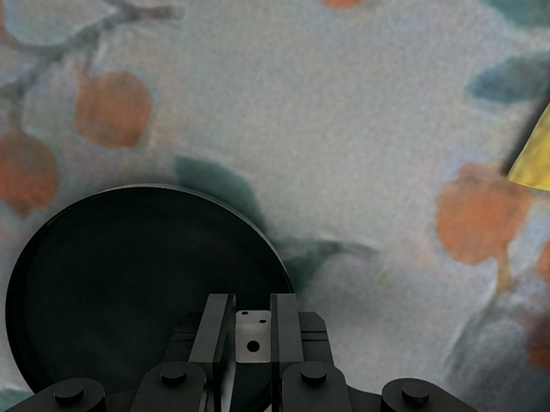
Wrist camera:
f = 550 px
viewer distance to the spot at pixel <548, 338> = 17 cm
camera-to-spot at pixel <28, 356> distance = 17 cm
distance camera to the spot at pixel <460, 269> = 17 cm
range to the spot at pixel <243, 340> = 15 cm
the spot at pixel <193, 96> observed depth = 15 cm
